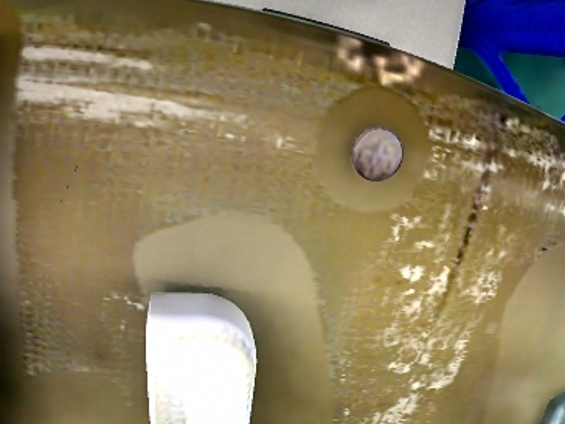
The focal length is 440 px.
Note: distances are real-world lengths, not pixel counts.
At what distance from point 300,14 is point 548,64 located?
723 millimetres

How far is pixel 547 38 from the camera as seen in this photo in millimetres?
574

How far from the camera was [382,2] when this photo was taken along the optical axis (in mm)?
612

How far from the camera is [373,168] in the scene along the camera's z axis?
0.125 metres

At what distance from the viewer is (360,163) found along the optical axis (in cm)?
12.4

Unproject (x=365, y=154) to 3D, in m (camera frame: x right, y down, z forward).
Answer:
(0.024, -0.016, 0.124)

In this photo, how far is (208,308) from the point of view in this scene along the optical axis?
116 millimetres

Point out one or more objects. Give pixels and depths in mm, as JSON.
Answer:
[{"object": "white rounded block", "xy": [196, 331], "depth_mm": 108}, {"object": "small round disc", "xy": [370, 159], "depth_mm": 124}]

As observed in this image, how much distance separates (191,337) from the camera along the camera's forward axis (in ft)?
0.351

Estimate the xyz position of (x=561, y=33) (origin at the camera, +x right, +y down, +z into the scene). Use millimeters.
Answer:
(430, -269, 542)

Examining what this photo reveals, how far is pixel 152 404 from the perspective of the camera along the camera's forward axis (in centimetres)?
11.0

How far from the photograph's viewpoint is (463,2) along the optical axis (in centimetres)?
64.2
